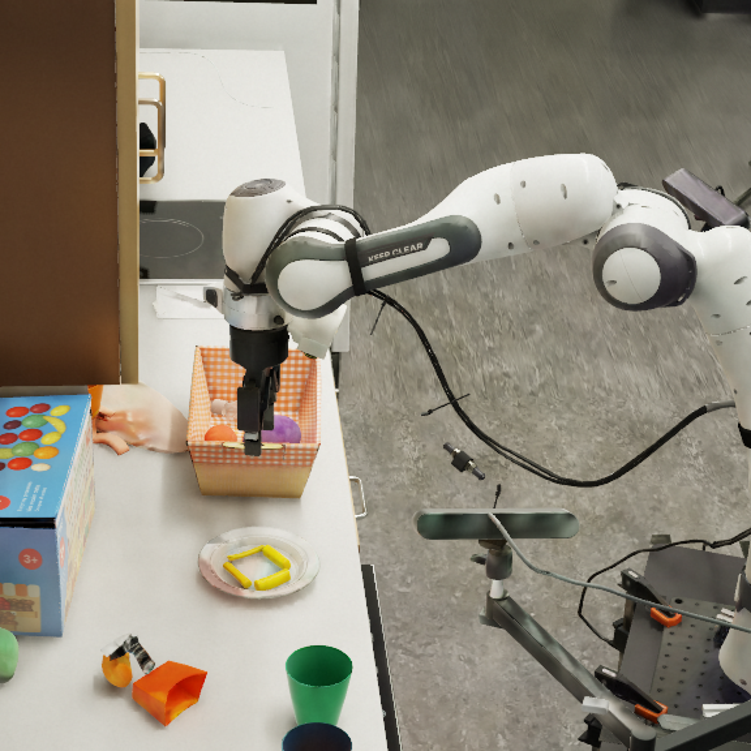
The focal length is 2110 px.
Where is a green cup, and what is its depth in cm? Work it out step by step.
Pixel: (322, 681)
Edge pixels: (288, 684), (347, 686)
Apparent size = sqrt((347 - 288)^2 + (686 - 684)^2) = 59 px
Real size ≈ 6.9 cm
Distance = focal length * real size / apparent size = 2110 * 6.9 / 59 = 246.8 cm
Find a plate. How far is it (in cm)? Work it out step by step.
Pixel: (223, 541)
Edge pixels: (198, 562), (320, 562)
Apparent size = 320 - 198 = 122 px
Real size ≈ 15.8 cm
Distance = focal length * real size / apparent size = 2110 * 15.8 / 122 = 273.3 cm
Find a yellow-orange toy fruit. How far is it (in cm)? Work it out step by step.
Pixel: (111, 665)
Edge pixels: (104, 674), (143, 648)
Apparent size = sqrt((143 - 104)^2 + (674 - 648)^2) = 47 px
Real size ≈ 5.6 cm
Distance = focal length * real size / apparent size = 2110 * 5.6 / 47 = 251.4 cm
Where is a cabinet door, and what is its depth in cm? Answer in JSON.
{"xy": [128, 350], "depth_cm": 215.6}
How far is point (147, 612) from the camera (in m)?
2.66
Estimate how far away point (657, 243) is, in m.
2.43
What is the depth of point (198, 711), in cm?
250.2
